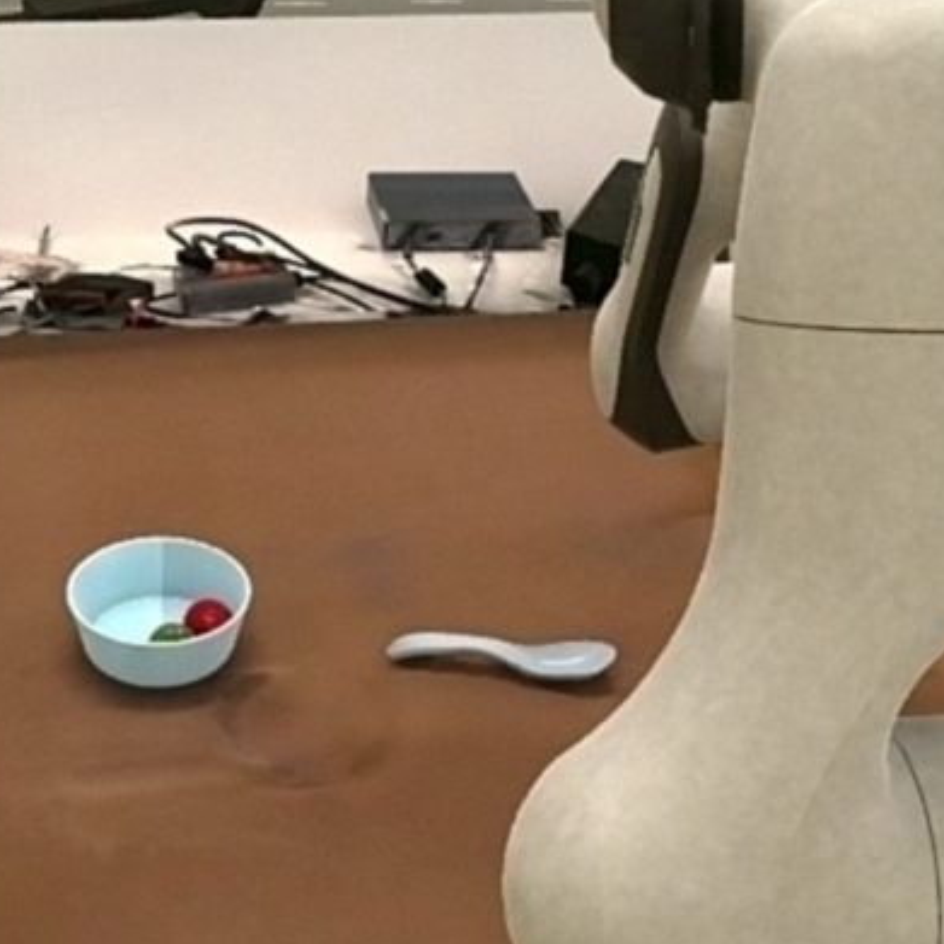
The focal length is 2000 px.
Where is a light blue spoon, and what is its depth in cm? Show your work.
Position in the image: (542, 667)
Edge pixels: (386, 649), (610, 663)
Size in pixels = √((610 − 386)² + (663 − 649)²) = 224 px
True size ≈ 14.8 cm
Depth = focal length × true size ÷ size in pixels = 2000 × 14.8 ÷ 224 = 132.1 cm
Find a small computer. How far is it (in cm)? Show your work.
Position in the image: (394, 213)
Edge pixels: (369, 211), (535, 211)
Size in pixels = 535 − 369 = 166 px
True size ≈ 15.5 cm
Depth = focal length × true size ÷ size in pixels = 2000 × 15.5 ÷ 166 = 186.7 cm
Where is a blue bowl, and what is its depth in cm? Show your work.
Position in the image: (131, 580)
Edge pixels: (72, 612), (243, 612)
Size in pixels = 243 − 72 = 171 px
True size ≈ 11.3 cm
Depth = focal length × true size ÷ size in pixels = 2000 × 11.3 ÷ 171 = 132.2 cm
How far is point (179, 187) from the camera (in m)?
1.956
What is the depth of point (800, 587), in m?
0.630
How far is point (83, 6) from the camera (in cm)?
245.9
